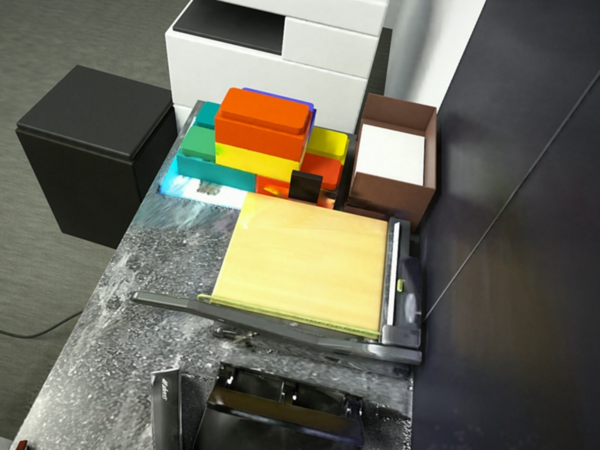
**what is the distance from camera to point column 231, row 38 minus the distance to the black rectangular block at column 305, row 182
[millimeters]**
by 504 mm

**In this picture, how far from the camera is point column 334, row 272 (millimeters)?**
Somewhere near 932 mm.

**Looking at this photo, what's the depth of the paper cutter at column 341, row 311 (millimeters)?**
About 882 mm.

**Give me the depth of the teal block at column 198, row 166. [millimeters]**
It's roughly 1073 mm from the lens.

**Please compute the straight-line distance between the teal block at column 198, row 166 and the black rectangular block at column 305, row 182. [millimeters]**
Straight line: 260 mm.

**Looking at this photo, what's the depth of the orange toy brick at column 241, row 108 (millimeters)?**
Somewhere near 951 mm.

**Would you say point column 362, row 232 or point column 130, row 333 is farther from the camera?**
Point column 362, row 232 is the more distant one.

